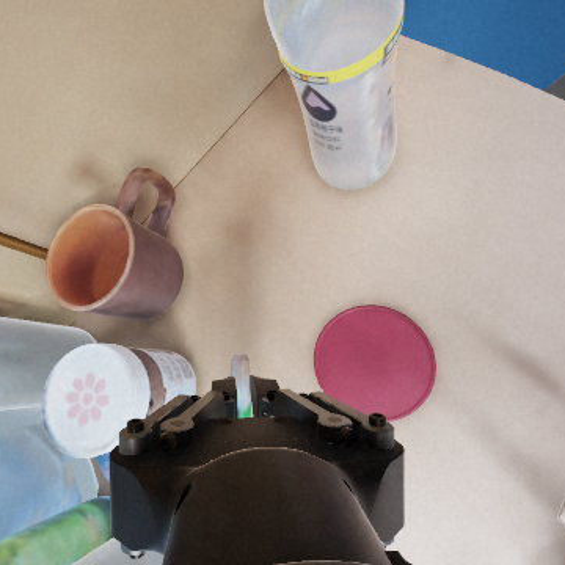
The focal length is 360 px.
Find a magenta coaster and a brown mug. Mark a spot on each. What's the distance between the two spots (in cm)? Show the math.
Magenta coaster: at (366, 355), depth ≈ 29.7 cm
Brown mug: at (121, 280), depth ≈ 29.5 cm
Gap across the image ≈ 20.8 cm
Depth gap = 29.7 - 29.5 = 0.2 cm
Straight-line distance = √(gap across the image² + depth gap²) = √(20.8² + 0.2²) = 20.8 cm
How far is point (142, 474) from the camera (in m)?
0.10
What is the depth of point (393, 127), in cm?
27.7
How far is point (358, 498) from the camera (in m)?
0.10
